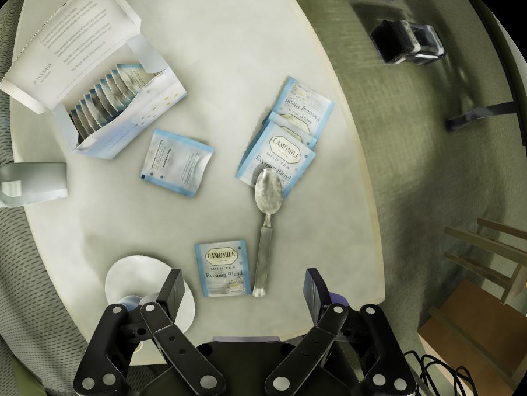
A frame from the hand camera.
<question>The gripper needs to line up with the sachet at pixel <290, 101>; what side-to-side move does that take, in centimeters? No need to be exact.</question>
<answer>6 centimeters to the right.</answer>
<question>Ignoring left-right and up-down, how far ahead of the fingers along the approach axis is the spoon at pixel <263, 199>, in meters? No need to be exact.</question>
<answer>Roughly 0.11 meters.</answer>
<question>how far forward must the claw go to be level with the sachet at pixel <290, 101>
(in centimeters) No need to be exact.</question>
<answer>Roughly 13 centimeters.</answer>
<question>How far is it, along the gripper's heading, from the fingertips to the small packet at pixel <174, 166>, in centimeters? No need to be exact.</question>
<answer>Roughly 12 centimeters.</answer>
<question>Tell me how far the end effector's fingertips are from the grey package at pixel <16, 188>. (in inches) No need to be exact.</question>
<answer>Roughly 11 inches.</answer>
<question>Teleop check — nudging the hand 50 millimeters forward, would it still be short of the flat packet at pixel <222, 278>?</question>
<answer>Yes.</answer>
